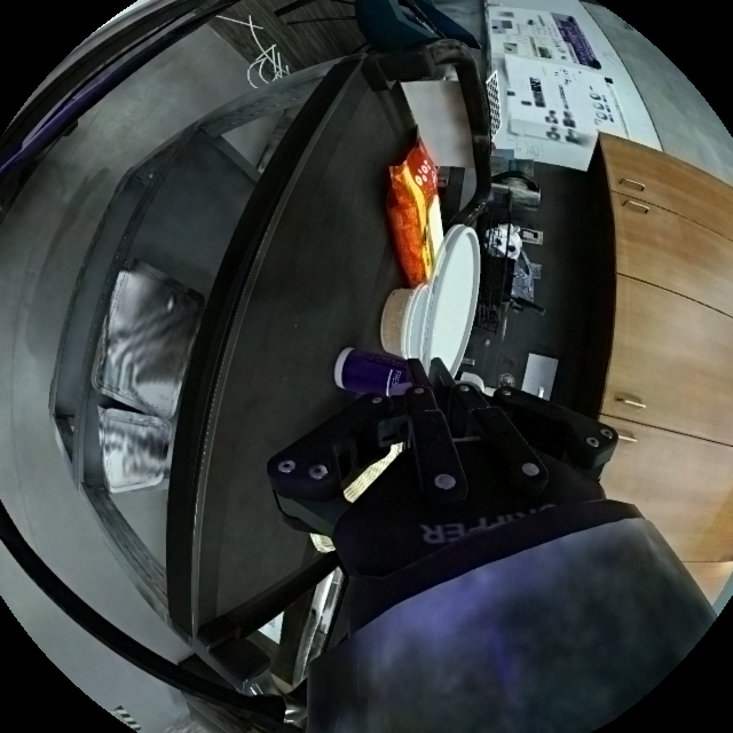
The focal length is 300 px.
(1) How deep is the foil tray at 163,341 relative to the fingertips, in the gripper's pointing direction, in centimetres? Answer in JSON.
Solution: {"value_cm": 19.4}
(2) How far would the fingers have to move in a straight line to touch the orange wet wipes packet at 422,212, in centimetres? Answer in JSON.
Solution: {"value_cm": 25.5}
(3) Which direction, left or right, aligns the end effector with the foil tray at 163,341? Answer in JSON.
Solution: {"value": "left"}
